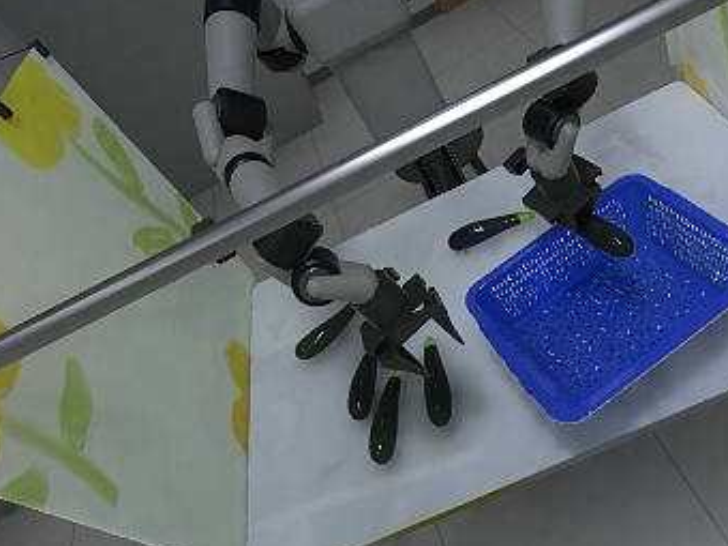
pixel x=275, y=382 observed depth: 115.5 centimetres.
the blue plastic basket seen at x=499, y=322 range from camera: 93.4 centimetres.
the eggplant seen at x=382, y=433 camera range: 92.3 centimetres.
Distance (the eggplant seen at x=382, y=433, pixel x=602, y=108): 183.0 centimetres.
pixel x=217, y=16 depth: 89.3 centimetres.
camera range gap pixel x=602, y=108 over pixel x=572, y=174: 146.6 centimetres.
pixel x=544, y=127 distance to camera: 67.5 centimetres.
